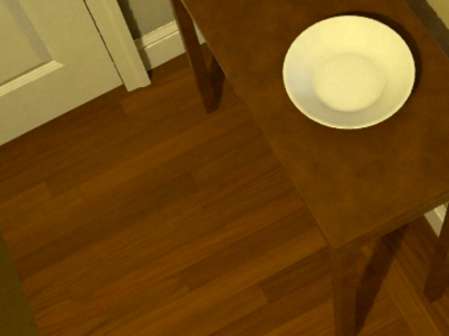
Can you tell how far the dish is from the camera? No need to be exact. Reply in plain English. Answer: That's 4 feet.
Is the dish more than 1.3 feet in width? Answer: no
